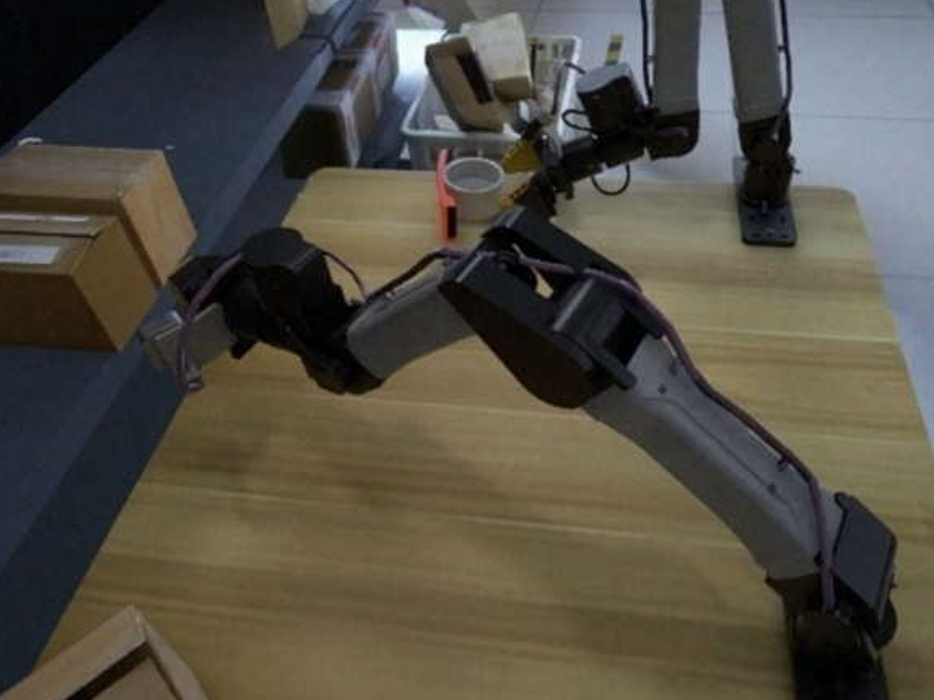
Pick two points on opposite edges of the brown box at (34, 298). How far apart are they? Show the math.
Actual size ~ 15.4 cm
Edge pixels: (32, 348), (40, 212)
Size in the image = sqrt((40 - 32)**2 + (348 - 212)**2) = 136 px
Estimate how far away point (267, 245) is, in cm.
66.7
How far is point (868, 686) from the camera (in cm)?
59.2
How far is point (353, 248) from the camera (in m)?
1.029
